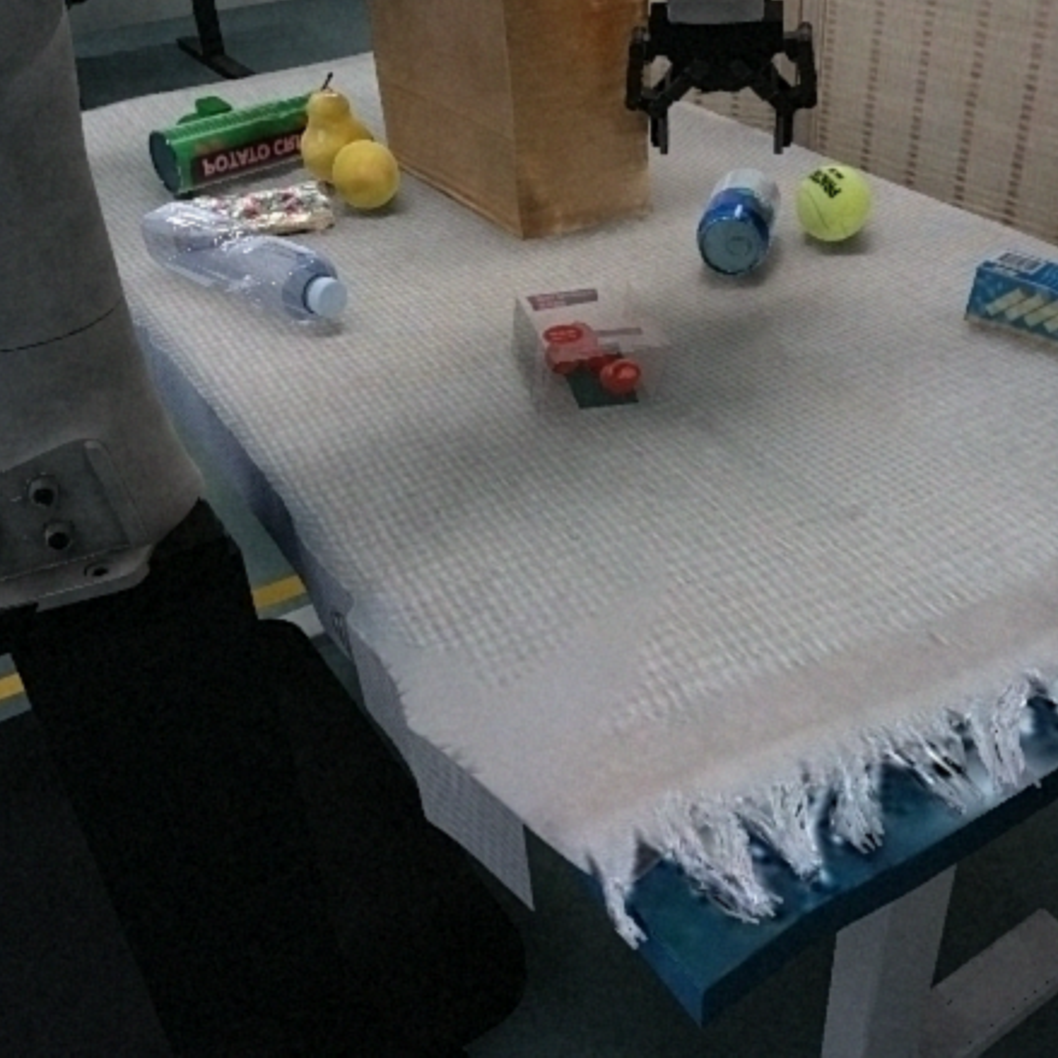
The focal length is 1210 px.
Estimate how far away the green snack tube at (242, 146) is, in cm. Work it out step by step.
Physical span ≈ 6.4 cm
Edges: (233, 111), (249, 173)
Span in the image = √((249 - 233)² + (173 - 111)²) = 64 px
Distance from the camera = focal length × physical span / span in the image = 1210 × 6.4 / 64 = 121.0 cm
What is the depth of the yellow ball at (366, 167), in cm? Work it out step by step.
Physical span ≈ 6.4 cm
Edges: (366, 140), (366, 207)
Span in the image = 207 - 140 = 67 px
Distance from the camera = focal length × physical span / span in the image = 1210 × 6.4 / 67 = 115.6 cm
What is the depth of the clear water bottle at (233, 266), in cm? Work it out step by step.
Physical span ≈ 6.2 cm
Edges: (223, 293), (250, 226)
Span in the image = √((250 - 223)² + (293 - 226)²) = 72 px
Distance from the camera = focal length × physical span / span in the image = 1210 × 6.2 / 72 = 104.2 cm
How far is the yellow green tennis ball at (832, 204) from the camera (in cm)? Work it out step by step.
Physical span ≈ 6.5 cm
Edges: (832, 166), (832, 241)
Span in the image = 241 - 166 = 75 px
Distance from the camera = focal length × physical span / span in the image = 1210 × 6.5 / 75 = 104.9 cm
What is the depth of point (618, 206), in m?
1.164
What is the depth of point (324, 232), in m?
1.164
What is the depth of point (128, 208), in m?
1.231
